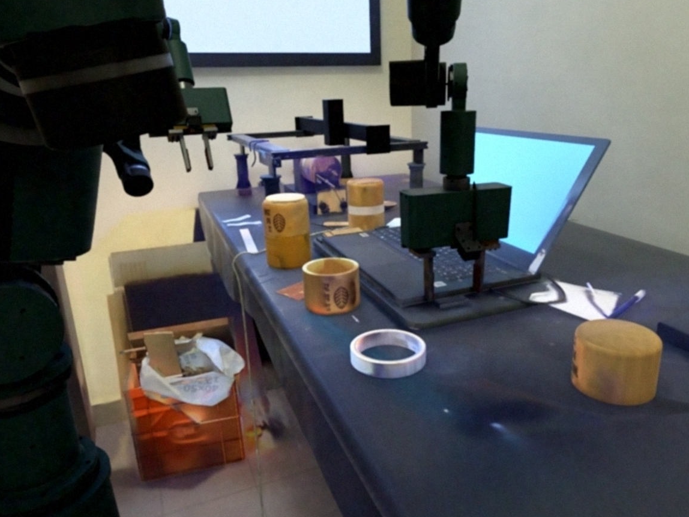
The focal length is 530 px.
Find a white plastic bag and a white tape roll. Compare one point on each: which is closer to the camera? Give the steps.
White plastic bag: at (218, 387), depth ≈ 155.8 cm
White tape roll: at (397, 365), depth ≈ 61.3 cm
Depths: 61.3 < 155.8
Answer: white tape roll
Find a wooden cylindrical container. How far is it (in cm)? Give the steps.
Pixel: (281, 257)
Edges: (265, 252), (310, 249)
Size in the image = √((310 - 265)² + (252 - 249)²) = 45 px
Actual size ≈ 8.5 cm
Distance = focal length · actual size / size in the image = 530 · 8.5 / 45 = 100.1 cm
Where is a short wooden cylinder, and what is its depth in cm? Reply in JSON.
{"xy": [611, 368], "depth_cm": 54.8}
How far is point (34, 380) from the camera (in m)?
0.59
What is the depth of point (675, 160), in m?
1.06
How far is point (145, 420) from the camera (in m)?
1.55
